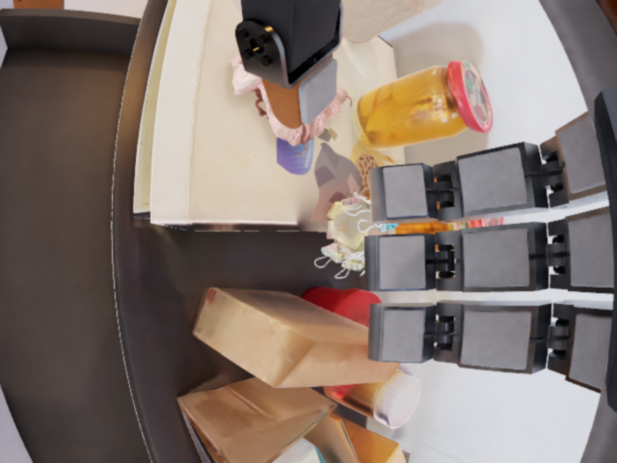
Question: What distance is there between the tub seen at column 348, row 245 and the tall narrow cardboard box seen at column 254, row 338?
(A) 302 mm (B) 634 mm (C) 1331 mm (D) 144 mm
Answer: (D)

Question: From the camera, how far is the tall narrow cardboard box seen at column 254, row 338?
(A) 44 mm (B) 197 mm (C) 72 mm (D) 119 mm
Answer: (B)

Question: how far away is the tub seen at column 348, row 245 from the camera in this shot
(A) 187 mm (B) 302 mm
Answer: (B)

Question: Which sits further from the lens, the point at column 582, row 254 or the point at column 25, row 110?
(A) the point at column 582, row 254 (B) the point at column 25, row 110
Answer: (B)

